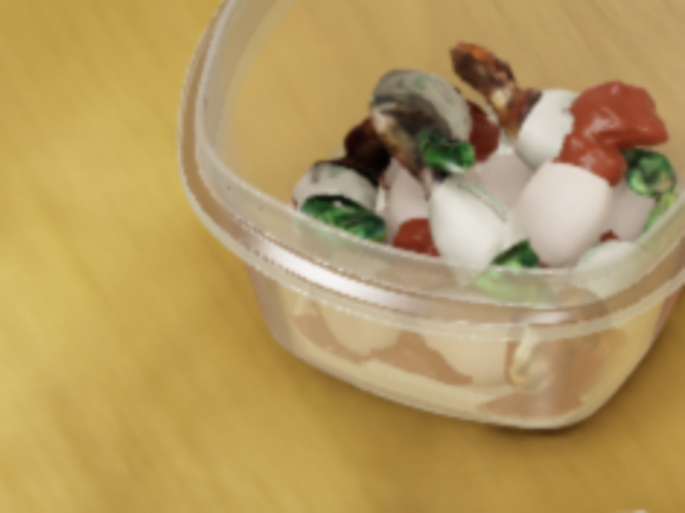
Q1. How far into the scene is the sweet at 601,118, counting from the camera? Give it in m.
A1. 1.26m, roughly.

Q2. How long would a straight line from the surface at 243,461 to the surface at 217,386 be? Give it in m.
A2. I'd say 0.02m.

Q3. Let me know the depth of the surface at 234,327. Give it in m.
A3. 1.27m from the camera.

Q4. does the surface at 243,461 exceed 3m in distance from the camera
A4. no

Q5. The sweet at 601,118 from the surface at 135,290, distance? Give it in m.
A5. The distance is about 0.11m.

